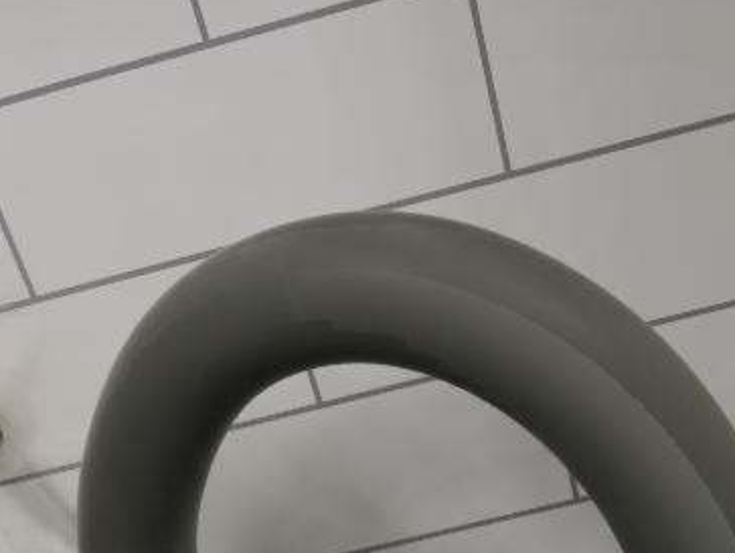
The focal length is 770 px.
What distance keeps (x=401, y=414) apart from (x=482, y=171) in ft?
0.177

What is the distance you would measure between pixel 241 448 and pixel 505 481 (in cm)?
5.9

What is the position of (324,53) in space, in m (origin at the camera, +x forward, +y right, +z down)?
(0.149, -0.008, -0.041)

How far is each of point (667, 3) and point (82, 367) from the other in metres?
0.137

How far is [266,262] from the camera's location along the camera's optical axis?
0.326ft

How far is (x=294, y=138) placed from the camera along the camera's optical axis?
0.153 m

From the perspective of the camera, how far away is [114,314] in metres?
0.161

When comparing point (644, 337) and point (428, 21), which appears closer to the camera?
point (644, 337)

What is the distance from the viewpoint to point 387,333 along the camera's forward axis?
0.307 ft

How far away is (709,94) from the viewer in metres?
0.149

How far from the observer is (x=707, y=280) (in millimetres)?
157

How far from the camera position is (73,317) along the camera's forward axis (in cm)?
16.2

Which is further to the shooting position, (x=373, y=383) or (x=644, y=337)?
(x=373, y=383)

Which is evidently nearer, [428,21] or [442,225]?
[442,225]

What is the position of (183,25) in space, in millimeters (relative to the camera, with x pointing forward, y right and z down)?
(149, -34, -46)

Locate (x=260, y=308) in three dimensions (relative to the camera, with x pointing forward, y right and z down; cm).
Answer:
(9.9, -1.4, 0.4)

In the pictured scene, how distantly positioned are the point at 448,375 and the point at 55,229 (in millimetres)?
98

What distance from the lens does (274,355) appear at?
101 mm

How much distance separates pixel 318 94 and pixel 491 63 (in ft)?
0.109

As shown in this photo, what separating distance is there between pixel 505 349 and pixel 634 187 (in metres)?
0.078

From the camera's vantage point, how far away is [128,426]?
0.372ft
